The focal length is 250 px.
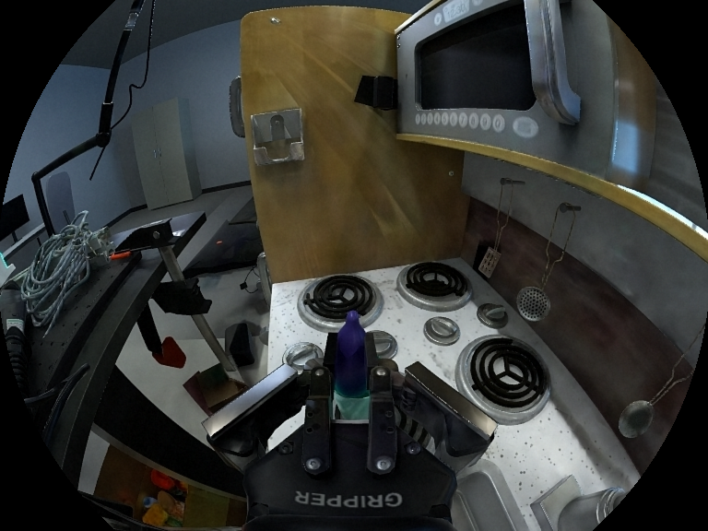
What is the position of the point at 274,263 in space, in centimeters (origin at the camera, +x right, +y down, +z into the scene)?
(-13.7, -0.4, 40.8)

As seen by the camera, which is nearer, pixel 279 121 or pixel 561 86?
pixel 561 86

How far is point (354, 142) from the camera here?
335 mm

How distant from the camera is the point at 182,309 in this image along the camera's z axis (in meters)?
0.245

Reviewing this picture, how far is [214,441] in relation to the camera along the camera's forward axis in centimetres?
7.5

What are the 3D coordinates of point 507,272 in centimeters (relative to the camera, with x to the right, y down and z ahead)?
(25.7, 1.2, 35.7)

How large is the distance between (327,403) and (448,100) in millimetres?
289

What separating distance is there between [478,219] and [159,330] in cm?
149.4

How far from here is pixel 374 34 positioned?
0.812 feet

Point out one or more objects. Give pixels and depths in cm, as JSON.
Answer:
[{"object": "hob knob", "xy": [439, 329], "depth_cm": 30.8}, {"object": "microwave door", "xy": [518, 82], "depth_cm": 11.8}, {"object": "hanging slotted spoon", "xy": [531, 296], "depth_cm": 24.6}, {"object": "hanging spatula", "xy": [485, 271], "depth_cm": 32.4}]

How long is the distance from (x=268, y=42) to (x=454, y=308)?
1.579 feet

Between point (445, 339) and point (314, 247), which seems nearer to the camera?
point (445, 339)

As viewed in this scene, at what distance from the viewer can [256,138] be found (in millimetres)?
293

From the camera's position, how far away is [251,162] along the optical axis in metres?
0.316

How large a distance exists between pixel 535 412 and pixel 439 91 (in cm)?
37.7

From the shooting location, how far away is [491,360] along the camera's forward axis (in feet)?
0.813

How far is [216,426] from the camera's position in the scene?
0.255ft

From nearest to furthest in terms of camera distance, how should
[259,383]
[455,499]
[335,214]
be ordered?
[259,383] → [455,499] → [335,214]
